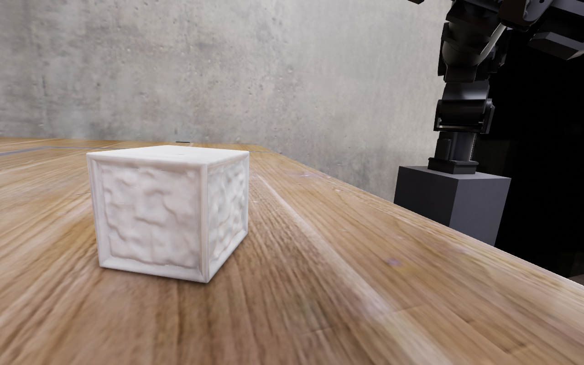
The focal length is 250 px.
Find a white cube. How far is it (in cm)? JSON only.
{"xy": [134, 209], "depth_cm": 10.6}
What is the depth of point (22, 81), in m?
0.649
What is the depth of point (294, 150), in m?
0.927
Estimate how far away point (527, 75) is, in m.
1.239
